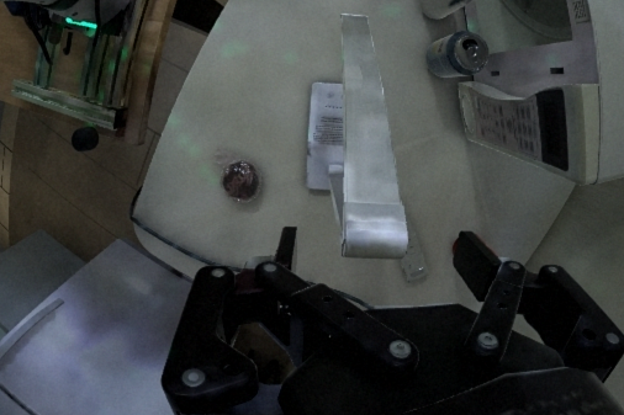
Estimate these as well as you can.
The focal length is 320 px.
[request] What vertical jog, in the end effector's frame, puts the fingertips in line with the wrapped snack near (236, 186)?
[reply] 3.1in down
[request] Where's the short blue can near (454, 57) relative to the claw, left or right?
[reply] Right
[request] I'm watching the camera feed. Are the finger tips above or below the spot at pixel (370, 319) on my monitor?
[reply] Above
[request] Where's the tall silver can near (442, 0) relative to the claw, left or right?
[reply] Right
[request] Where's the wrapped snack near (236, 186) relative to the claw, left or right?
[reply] Left
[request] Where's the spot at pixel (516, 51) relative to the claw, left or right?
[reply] Right
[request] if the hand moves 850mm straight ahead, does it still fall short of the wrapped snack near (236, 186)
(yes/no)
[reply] No
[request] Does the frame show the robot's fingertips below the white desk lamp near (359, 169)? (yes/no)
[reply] Yes
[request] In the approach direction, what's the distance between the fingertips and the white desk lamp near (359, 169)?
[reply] Roughly 1.3in
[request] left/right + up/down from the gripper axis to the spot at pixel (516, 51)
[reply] 9.1in right and 5.6in up
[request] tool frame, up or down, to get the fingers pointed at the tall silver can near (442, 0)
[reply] Up
